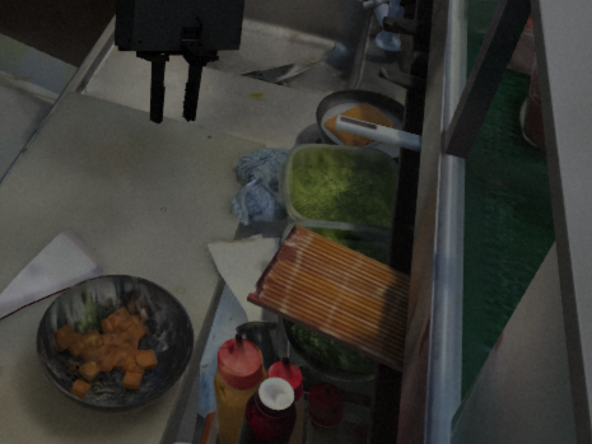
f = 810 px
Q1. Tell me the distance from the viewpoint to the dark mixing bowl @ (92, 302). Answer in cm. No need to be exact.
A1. 97

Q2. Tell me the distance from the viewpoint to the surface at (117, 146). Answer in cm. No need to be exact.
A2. 122

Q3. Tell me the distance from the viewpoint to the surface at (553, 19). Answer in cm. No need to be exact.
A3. 54

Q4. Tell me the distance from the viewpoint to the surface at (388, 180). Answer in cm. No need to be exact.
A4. 123

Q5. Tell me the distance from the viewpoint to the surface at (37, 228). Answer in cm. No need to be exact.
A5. 108

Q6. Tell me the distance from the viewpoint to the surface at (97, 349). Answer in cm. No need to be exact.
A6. 96

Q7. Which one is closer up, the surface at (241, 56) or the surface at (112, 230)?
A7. surface at (112, 230)

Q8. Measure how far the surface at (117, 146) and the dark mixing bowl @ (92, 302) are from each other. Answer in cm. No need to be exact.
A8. 32

